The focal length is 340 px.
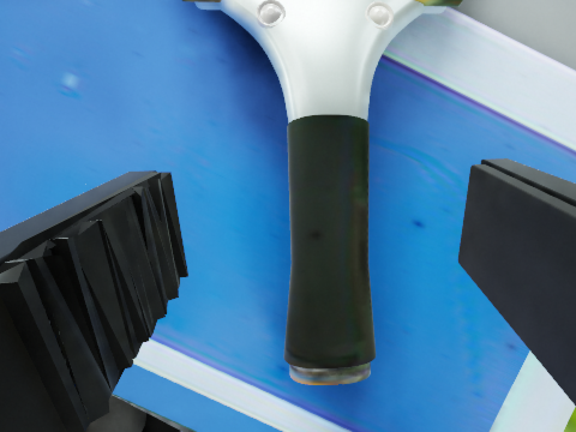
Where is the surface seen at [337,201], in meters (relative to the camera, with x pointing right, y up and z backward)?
(0.015, 0.004, -0.098)

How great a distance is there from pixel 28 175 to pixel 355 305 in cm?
13.9

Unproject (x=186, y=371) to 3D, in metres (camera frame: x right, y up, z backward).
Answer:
(-0.041, -0.064, -0.143)

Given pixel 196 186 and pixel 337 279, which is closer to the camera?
pixel 337 279

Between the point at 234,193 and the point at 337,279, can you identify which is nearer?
the point at 337,279

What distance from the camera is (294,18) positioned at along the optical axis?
110 millimetres

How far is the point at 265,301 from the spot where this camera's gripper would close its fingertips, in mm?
66

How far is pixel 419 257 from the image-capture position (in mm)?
132

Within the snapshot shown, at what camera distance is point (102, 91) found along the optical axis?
0.14 metres

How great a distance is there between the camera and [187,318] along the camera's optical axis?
14.2 centimetres

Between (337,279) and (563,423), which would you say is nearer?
(337,279)

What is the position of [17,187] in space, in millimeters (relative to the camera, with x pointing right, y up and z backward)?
(-107, 11, -148)

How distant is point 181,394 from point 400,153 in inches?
5.22

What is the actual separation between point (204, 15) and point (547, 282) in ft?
0.48

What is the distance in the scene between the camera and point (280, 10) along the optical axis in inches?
4.36

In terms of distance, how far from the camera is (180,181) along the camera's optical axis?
0.463ft

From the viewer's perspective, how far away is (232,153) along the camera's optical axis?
0.14 m

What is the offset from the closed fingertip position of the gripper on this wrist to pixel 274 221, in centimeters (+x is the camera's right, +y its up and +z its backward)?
(-1.4, -0.1, -5.3)

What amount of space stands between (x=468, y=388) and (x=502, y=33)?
149 mm

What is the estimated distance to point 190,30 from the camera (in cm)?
13.9

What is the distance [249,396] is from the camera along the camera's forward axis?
0.14m

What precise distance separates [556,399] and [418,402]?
58 mm

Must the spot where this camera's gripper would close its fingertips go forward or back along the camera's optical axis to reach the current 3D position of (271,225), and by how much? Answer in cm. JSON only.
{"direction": "forward", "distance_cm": 5.4}

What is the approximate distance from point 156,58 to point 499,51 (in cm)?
13.9

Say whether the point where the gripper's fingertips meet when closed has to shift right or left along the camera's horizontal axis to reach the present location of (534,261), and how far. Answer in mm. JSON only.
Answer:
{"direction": "right", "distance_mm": 34}
